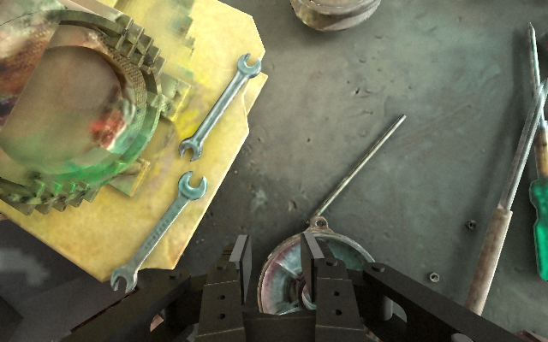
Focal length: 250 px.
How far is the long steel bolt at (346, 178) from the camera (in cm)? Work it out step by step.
Physical size ≈ 13.6 cm
Edge pixels: (307, 223), (404, 114)
Apparent size = √((404 - 307)² + (223 - 114)²) = 146 px
Distance = focal length × physical size / apparent size = 250 × 13.6 / 146 = 23.3 cm
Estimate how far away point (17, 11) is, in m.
0.098
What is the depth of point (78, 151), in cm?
16.9
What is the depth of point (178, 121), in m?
0.215
